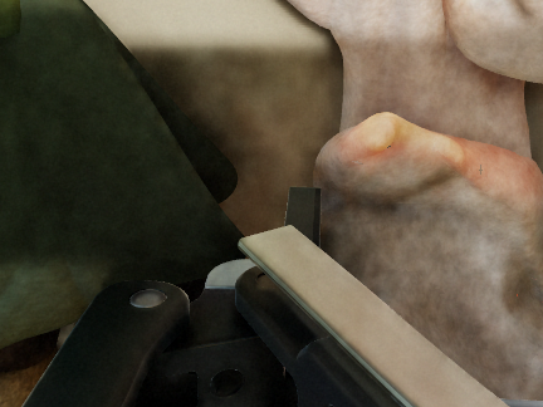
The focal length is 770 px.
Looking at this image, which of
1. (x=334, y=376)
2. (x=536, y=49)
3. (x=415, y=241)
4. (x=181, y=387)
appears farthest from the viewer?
(x=415, y=241)

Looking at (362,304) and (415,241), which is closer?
(362,304)

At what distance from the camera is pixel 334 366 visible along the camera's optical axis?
0.302 ft

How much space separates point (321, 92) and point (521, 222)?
0.06m

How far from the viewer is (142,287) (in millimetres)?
116

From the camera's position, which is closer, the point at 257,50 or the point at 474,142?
the point at 474,142

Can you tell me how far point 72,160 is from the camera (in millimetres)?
132

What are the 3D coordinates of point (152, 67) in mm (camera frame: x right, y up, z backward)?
(-29, 33, -186)

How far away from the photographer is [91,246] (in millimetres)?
138

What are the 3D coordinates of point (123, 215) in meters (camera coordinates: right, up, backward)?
(-0.026, -0.002, -0.136)

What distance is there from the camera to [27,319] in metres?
0.15

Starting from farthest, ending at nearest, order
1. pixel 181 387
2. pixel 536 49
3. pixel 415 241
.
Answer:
pixel 415 241 > pixel 536 49 > pixel 181 387

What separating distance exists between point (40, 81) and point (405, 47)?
0.243 ft

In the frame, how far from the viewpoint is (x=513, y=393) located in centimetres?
16.0

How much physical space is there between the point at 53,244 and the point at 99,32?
0.125 feet

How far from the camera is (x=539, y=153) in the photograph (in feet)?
0.62

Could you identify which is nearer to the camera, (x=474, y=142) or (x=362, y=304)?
(x=362, y=304)

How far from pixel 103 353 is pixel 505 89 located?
10.5 centimetres

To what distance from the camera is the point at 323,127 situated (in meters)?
0.19

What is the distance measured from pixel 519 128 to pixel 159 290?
8.9 centimetres

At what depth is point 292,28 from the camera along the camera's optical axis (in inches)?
7.13

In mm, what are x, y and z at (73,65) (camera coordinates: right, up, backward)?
(-32, 22, -127)

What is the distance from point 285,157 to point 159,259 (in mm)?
60
